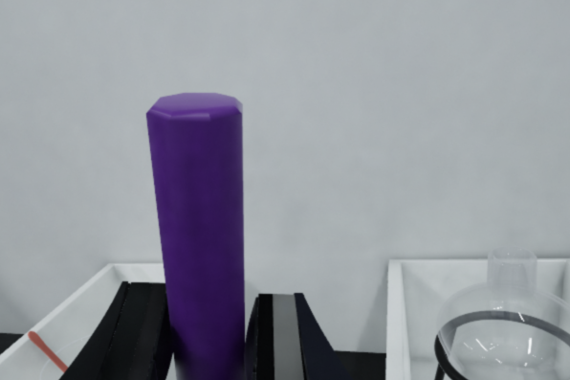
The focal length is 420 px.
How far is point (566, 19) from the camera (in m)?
0.295
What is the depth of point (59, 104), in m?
0.436
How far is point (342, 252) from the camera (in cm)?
41.0
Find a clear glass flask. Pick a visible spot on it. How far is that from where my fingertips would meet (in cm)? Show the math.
Where the fingertips would meet: pixel (212, 310), depth ≈ 11.8 cm
Clear glass flask: pixel (548, 355), depth ≈ 20.7 cm
Ahead = object depth - fingertip depth = 20.7 - 11.8 = 8.9 cm
Right of the fingertips ≈ 15.5 cm
Down from the fingertips ≈ 4.4 cm
Straight-line distance = sqrt(ahead^2 + right^2 + down^2) = sqrt(8.9^2 + 15.5^2 + 4.4^2) = 18.4 cm
